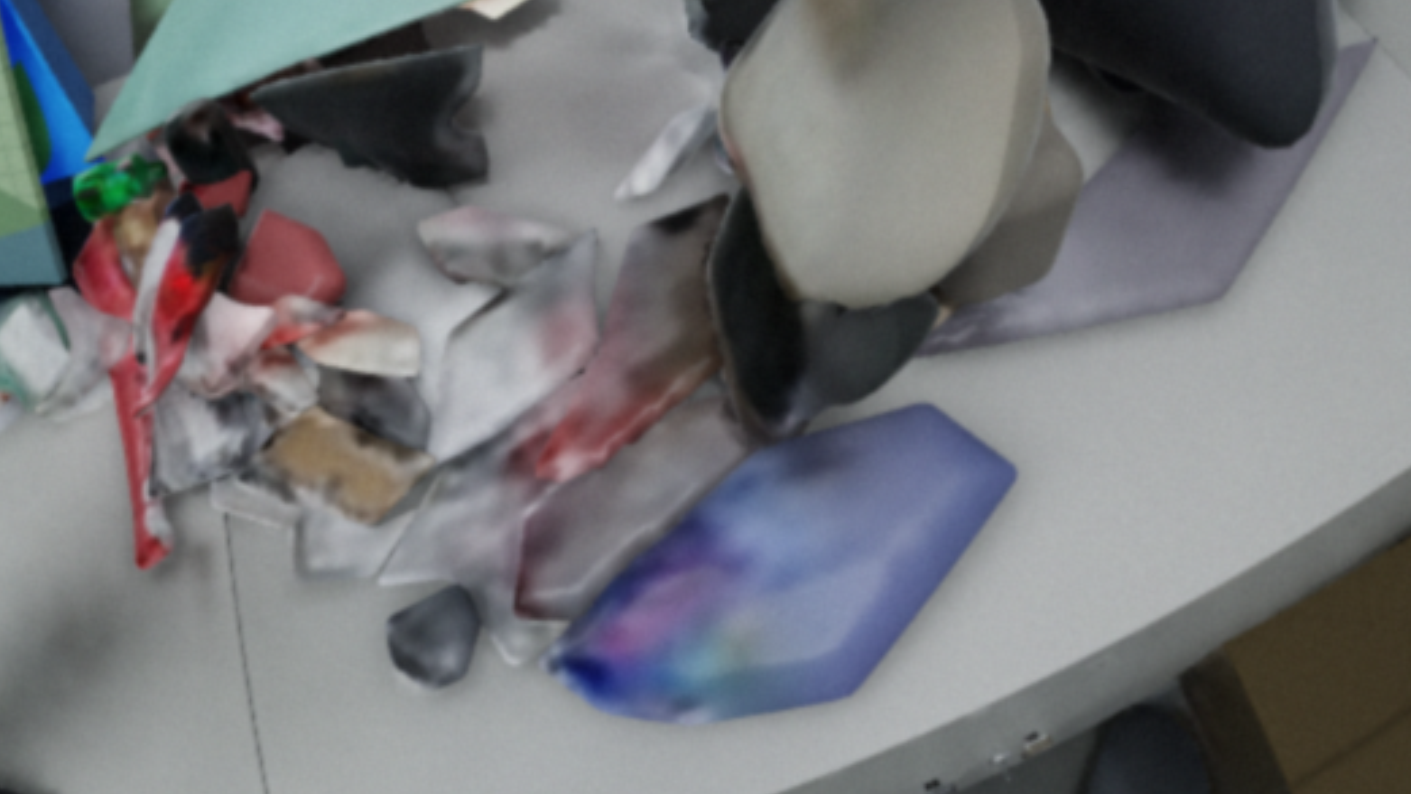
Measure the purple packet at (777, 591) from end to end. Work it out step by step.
Real span: about 18.8 cm
Edges: (649, 720), (951, 417)
Span in the image = sqrt((951 - 649)^2 + (720 - 417)^2) = 428 px
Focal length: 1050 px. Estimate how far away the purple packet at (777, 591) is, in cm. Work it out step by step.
Distance from the camera = focal length * real span / span in the image = 1050 * 18.8 / 428 = 46.1 cm
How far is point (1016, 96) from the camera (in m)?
0.39
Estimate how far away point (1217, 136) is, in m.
0.56
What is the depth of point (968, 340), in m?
0.50
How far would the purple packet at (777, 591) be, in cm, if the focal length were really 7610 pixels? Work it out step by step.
Distance from the camera = focal length * real span / span in the image = 7610 * 18.8 / 428 = 334.3 cm
